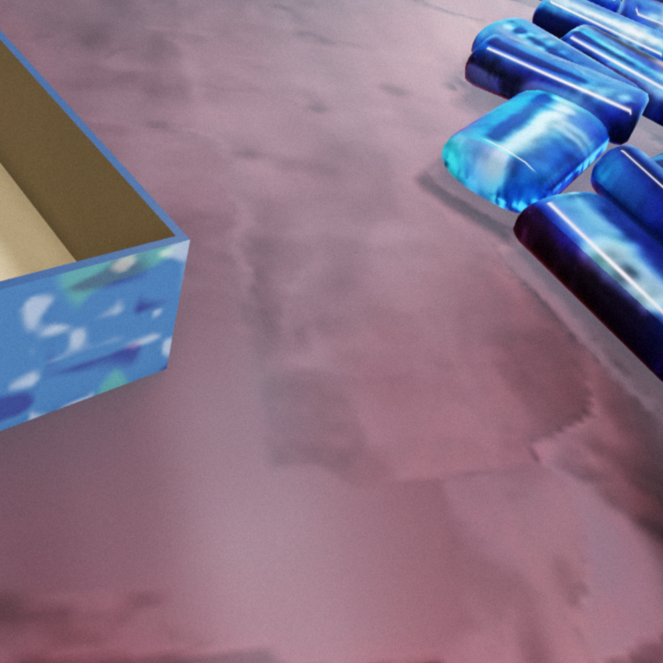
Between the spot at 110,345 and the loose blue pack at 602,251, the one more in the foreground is the spot at 110,345.
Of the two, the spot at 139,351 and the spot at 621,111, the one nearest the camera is the spot at 139,351.
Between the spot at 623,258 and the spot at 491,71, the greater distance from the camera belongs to the spot at 491,71.
